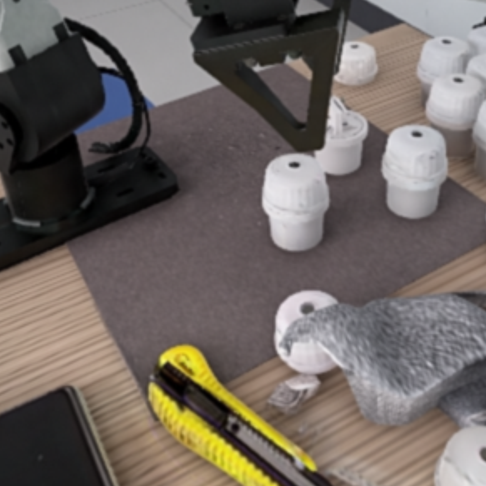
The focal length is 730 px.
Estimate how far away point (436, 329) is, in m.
0.429
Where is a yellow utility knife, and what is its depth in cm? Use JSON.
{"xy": [187, 396], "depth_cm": 41.9}
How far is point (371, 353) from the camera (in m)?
0.409
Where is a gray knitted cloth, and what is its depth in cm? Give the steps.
Position in the image: (446, 346)
Opposite edges: (410, 297), (416, 418)
Span in pixels = sqrt((416 - 410)^2 + (418 - 297)^2) = 121 px
Real span ≈ 7.0 cm
Depth = focal length * real span / span in pixels = 730 * 7.0 / 121 = 42.2 cm
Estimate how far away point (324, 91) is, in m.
0.339
